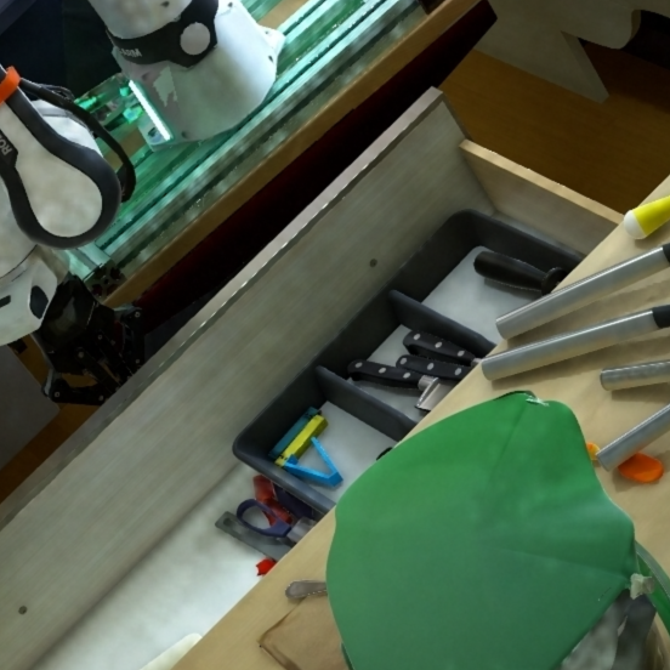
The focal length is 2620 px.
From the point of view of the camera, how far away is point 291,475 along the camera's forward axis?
2.522m

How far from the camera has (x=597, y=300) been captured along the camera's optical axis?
2.207 meters

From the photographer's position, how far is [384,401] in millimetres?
2532

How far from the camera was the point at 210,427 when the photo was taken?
2.549 m

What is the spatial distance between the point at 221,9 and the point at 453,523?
3.543 feet

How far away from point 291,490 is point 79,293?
0.286 metres

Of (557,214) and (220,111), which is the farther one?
(220,111)

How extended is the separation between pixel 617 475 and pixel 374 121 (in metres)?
0.841

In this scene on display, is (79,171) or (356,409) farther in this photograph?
(356,409)

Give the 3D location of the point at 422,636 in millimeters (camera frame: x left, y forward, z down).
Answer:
(-58, 1730, 199)

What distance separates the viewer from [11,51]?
9.434 feet

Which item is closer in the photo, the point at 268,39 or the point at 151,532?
the point at 151,532

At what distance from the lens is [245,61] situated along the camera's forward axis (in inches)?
107.89

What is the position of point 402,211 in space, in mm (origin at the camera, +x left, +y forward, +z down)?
(-67, 2588, -122)

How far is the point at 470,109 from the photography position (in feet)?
13.019

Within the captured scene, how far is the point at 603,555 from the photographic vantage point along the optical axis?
5.564ft

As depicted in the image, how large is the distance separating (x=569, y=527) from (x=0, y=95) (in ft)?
2.666
